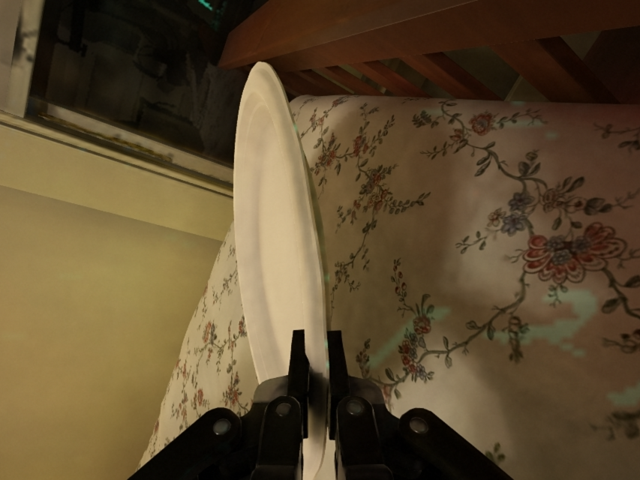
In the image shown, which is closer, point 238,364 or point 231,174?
point 238,364

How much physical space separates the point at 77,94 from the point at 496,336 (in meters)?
0.823

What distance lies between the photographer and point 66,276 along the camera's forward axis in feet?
2.495

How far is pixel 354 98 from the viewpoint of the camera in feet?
1.380

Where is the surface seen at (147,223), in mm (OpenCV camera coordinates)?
(-399, -37, 771)

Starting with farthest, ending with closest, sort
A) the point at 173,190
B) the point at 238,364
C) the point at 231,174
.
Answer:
the point at 231,174
the point at 173,190
the point at 238,364

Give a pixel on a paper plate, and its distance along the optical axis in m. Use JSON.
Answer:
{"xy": [288, 299], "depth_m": 0.237}

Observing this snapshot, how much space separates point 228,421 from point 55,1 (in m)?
0.816

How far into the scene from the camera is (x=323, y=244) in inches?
5.92

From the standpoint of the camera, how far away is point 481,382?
0.640ft

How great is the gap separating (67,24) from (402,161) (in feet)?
2.291

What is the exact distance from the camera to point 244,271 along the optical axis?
336mm

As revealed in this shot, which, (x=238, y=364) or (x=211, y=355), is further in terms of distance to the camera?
(x=211, y=355)

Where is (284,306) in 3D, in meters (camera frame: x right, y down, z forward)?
(-0.026, 0.049, 0.250)

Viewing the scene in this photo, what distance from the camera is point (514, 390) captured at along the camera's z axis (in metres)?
0.180

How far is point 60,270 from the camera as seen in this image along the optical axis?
75.0 centimetres

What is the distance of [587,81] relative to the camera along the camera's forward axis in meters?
0.228

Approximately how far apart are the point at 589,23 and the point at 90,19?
2.555ft
